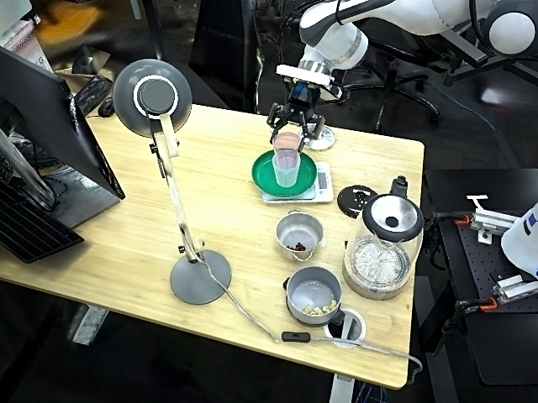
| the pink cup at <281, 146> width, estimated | 6 centimetres |
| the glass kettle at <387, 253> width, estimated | 14 centimetres |
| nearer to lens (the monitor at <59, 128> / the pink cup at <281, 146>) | the monitor |
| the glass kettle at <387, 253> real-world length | 28 centimetres |
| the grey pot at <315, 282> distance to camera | 100 centimetres |
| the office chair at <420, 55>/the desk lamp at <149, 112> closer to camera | the desk lamp |
